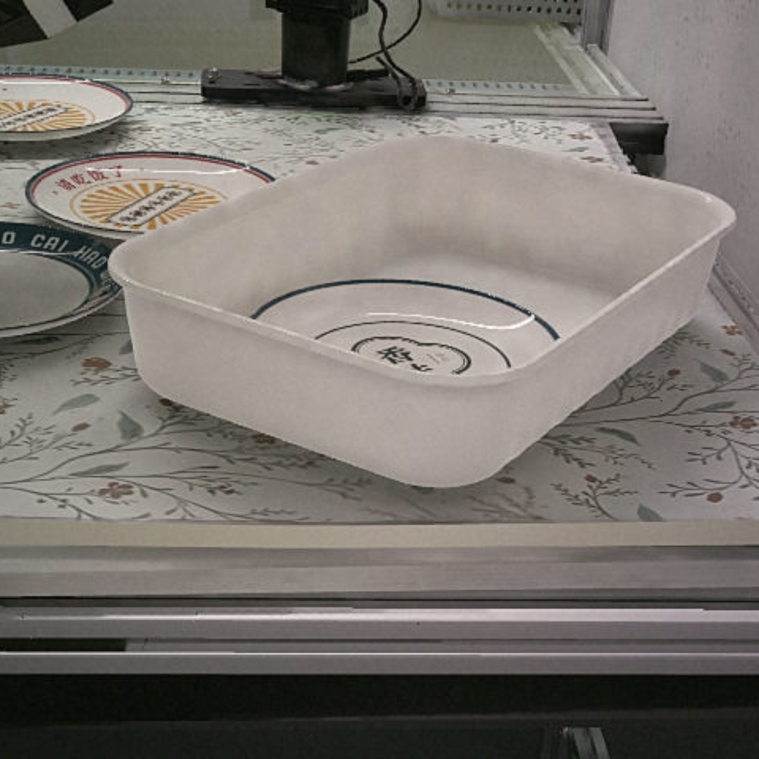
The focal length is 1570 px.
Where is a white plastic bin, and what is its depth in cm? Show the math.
Location: (272, 242)
Edges: (126, 240), (643, 355)
Size in the image = sqrt((643 - 126)^2 + (355 - 240)^2) = 530 px
Real size: about 29.0 cm
Depth = focal length * real size / size in the image = 1570 * 29.0 / 530 = 85.9 cm
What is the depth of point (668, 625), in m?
0.711
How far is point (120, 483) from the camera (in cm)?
75.6
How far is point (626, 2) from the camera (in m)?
1.585
